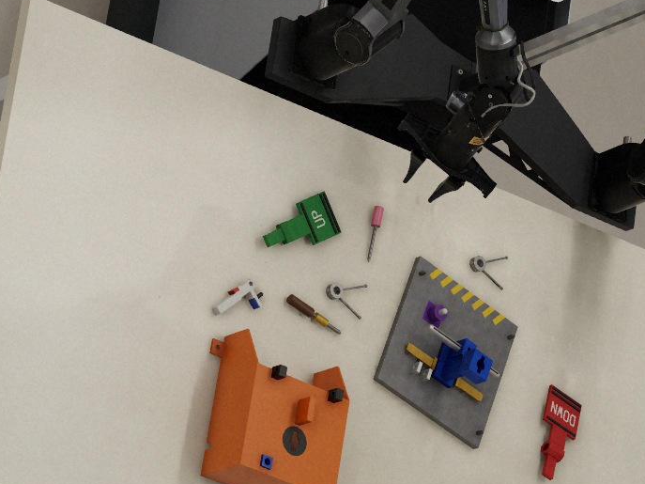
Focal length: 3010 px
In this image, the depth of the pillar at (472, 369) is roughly 4.4 meters.
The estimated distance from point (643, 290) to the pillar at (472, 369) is 0.5 meters.
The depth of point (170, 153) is 4.3 meters.
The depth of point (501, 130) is 4.6 meters.
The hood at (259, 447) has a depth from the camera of 4.1 meters.
